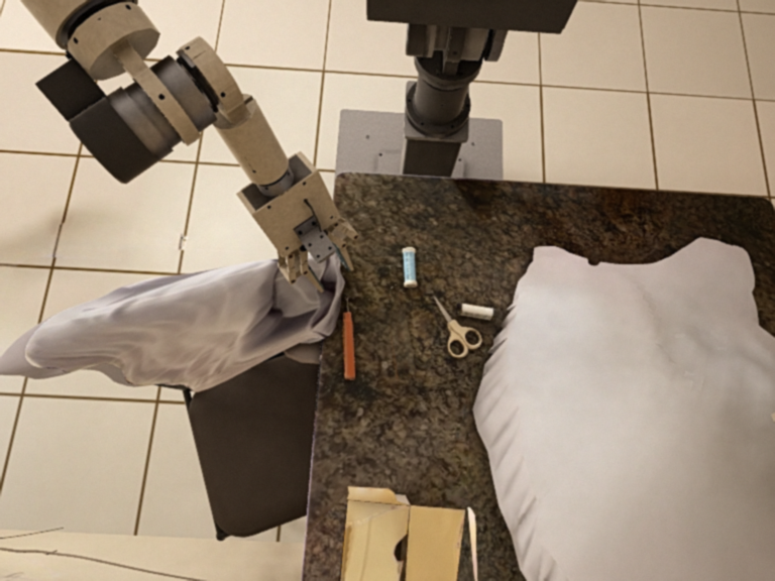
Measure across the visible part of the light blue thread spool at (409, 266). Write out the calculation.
Physical span: about 6.3 cm
Edges: (409, 247), (410, 287)
Apparent span = sqrt((410 - 409)^2 + (287 - 247)^2) = 40 px
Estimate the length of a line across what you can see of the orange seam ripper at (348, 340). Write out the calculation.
Physical span: about 12.2 cm
Edges: (346, 299), (350, 379)
Apparent span = sqrt((350 - 346)^2 + (379 - 299)^2) = 80 px
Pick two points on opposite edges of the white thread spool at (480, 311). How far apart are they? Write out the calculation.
Physical span: about 6.1 cm
Edges: (456, 308), (495, 314)
Apparent span = sqrt((495 - 456)^2 + (314 - 308)^2) = 39 px
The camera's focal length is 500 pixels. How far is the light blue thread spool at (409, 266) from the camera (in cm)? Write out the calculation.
Depth = focal length * physical span / apparent span = 500 * 6.3 / 40 = 78.8 cm
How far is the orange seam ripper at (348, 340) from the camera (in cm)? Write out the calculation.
Depth = focal length * physical span / apparent span = 500 * 12.2 / 80 = 76.2 cm
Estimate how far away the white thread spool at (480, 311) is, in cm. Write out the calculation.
Depth = focal length * physical span / apparent span = 500 * 6.1 / 39 = 78.2 cm
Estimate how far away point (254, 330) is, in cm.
74.2
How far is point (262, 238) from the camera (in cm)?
170.8
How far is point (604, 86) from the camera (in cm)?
191.9
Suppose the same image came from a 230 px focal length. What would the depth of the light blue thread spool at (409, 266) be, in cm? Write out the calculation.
Depth = focal length * physical span / apparent span = 230 * 6.3 / 40 = 36.2 cm
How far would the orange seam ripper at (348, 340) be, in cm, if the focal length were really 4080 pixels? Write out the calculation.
Depth = focal length * physical span / apparent span = 4080 * 12.2 / 80 = 622.2 cm
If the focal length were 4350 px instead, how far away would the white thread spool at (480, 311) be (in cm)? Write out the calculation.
Depth = focal length * physical span / apparent span = 4350 * 6.1 / 39 = 680.4 cm
